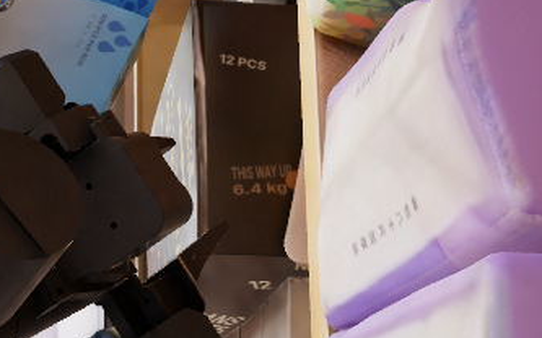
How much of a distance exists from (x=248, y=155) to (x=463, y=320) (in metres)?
0.474

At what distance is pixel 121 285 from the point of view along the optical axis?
1.890 feet

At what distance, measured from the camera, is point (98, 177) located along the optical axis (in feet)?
1.687

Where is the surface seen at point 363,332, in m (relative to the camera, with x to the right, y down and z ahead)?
(0.026, 0.046, 0.343)

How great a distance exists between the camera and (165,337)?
55.1cm

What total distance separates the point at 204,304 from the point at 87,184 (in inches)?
3.59

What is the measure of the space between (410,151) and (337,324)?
102mm

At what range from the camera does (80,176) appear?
517mm

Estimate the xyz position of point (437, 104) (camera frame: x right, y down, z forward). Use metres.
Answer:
(0.039, -0.015, 0.285)

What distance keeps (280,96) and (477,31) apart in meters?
0.475

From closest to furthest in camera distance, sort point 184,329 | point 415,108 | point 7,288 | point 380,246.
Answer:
point 415,108
point 380,246
point 7,288
point 184,329

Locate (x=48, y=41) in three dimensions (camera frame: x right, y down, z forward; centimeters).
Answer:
(-13.5, -7.7, 72.8)

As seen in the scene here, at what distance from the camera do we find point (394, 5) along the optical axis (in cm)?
40.0

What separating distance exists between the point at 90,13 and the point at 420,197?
18.14 inches

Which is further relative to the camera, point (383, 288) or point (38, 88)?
point (38, 88)

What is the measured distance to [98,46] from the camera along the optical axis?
0.728 meters

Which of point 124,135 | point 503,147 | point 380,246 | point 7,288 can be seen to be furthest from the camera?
point 124,135

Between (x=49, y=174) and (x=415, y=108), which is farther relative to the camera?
(x=49, y=174)

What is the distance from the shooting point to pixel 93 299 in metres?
0.561

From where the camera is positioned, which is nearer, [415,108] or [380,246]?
[415,108]

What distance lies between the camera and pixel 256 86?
2.452ft

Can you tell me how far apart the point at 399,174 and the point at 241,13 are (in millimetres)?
453

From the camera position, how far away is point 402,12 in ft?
1.116
